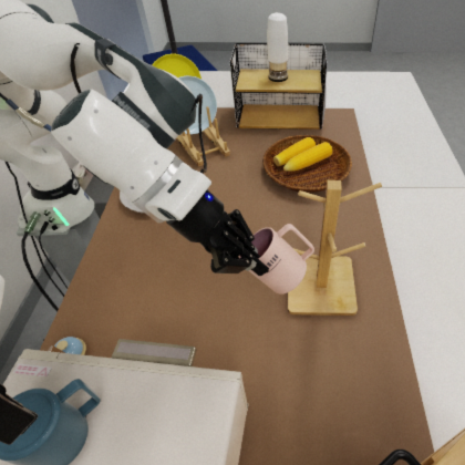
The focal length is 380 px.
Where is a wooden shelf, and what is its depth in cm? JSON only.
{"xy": [268, 96], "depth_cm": 147.5}
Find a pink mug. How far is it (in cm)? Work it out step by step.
Position in the image: (281, 277)
Opposite edges: (260, 279), (298, 231)
Size in pixels = √((298 - 260)² + (279 - 231)²) = 61 px
Actual size ≈ 10.5 cm
Depth = focal length · actual size / size in pixels = 380 · 10.5 / 61 = 65.4 cm
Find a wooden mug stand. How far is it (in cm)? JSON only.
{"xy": [326, 297], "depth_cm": 88.7}
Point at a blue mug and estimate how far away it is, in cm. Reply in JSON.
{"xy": [43, 453], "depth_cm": 44.7}
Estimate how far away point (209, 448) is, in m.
0.516
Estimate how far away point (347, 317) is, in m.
0.867
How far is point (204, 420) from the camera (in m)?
0.540
